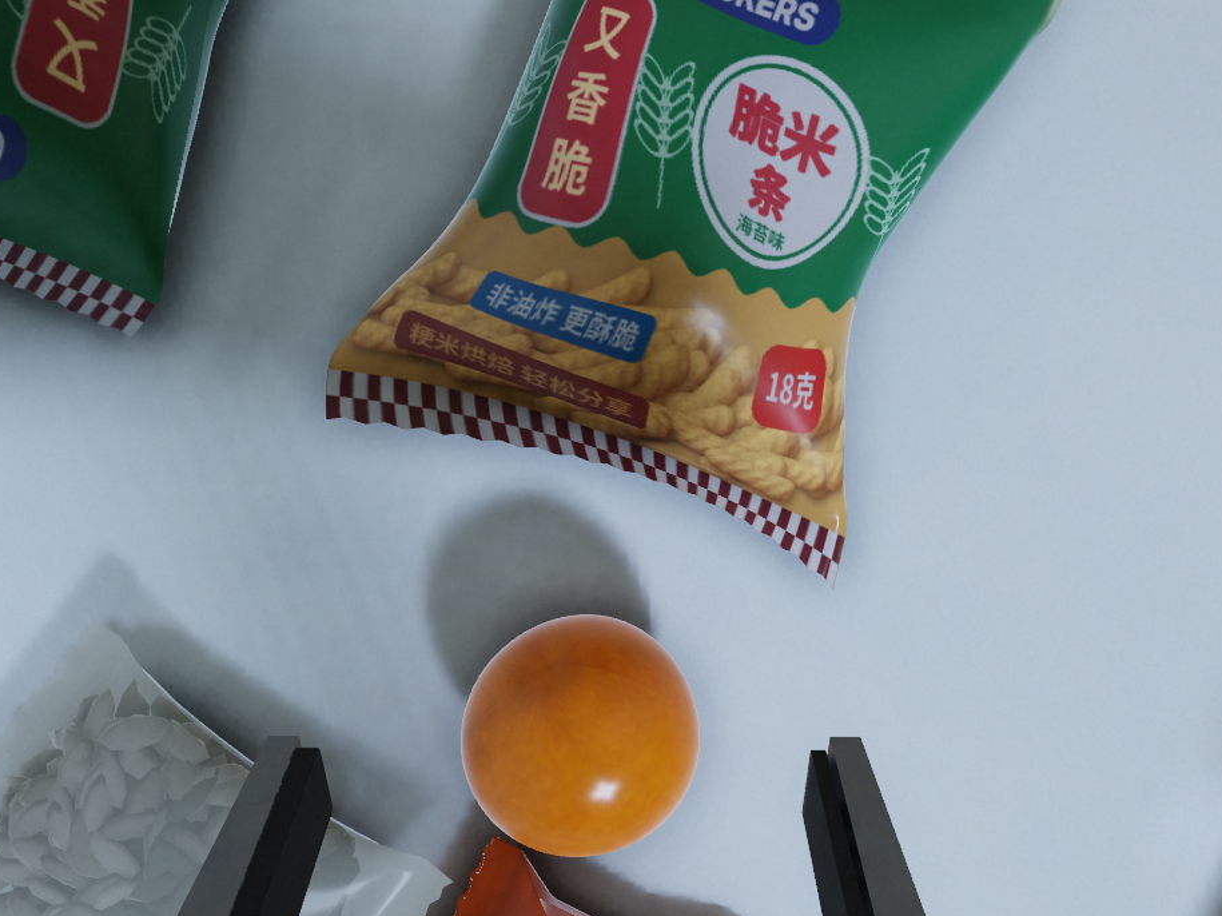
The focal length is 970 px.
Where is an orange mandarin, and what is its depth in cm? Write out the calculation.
Position in the image: (615, 715)
Endpoints: (471, 791), (687, 683)
Size in pixels = √((687 − 471)² + (791 − 683)²) = 241 px
Physical size ≈ 4.5 cm
Depth = focal length × physical size / size in pixels = 970 × 4.5 / 241 = 18.1 cm
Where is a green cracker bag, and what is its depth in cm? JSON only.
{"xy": [677, 128], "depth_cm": 16.9}
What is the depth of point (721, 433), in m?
0.184
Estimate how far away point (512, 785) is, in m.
0.171
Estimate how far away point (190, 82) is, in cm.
19.7
